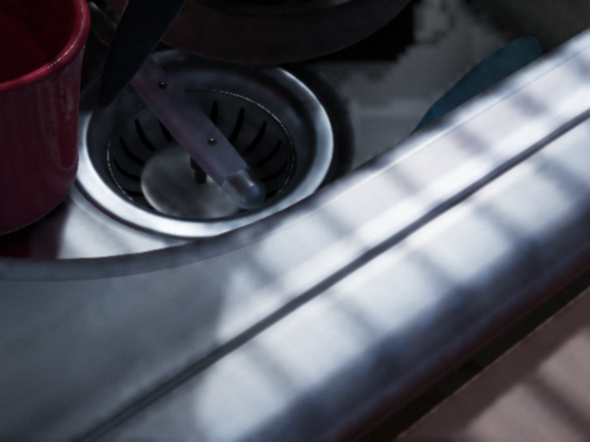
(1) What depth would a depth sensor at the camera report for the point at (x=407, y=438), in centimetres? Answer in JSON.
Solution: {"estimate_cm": 21.5}
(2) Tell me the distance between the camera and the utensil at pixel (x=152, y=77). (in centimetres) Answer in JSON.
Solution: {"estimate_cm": 53.0}
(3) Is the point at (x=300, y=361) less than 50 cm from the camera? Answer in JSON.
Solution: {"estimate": true}
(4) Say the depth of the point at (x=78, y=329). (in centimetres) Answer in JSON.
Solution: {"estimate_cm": 21.3}
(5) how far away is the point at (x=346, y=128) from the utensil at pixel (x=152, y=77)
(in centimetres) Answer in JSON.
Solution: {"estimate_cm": 8.4}
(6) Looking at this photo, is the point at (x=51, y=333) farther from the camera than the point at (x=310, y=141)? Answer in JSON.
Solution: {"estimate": false}
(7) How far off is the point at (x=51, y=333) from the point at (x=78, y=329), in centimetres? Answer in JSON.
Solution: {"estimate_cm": 0.4}
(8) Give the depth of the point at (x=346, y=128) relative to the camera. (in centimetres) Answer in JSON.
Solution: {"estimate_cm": 52.7}
